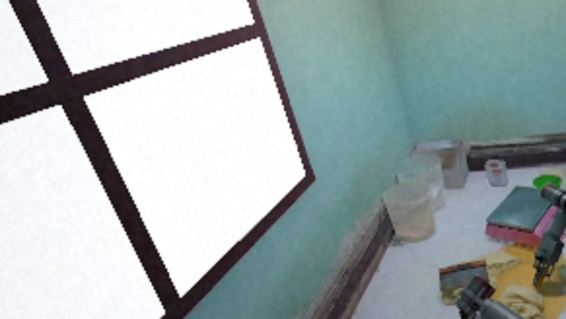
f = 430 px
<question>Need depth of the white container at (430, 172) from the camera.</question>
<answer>Estimated at 7.4 feet.</answer>
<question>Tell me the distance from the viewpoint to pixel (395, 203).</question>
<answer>6.9 feet.</answer>
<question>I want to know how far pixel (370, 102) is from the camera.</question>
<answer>7.3 feet, roughly.</answer>
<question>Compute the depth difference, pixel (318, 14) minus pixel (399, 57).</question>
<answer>Just about -2.2 feet.</answer>
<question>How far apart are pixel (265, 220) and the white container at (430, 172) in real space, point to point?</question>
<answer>3.8 feet</answer>
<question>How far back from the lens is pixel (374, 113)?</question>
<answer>It's roughly 7.4 feet from the lens.</answer>
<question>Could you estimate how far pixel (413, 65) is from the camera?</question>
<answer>I'd say 8.2 feet.</answer>
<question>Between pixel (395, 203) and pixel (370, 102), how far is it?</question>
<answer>Estimated: 1.8 feet.</answer>
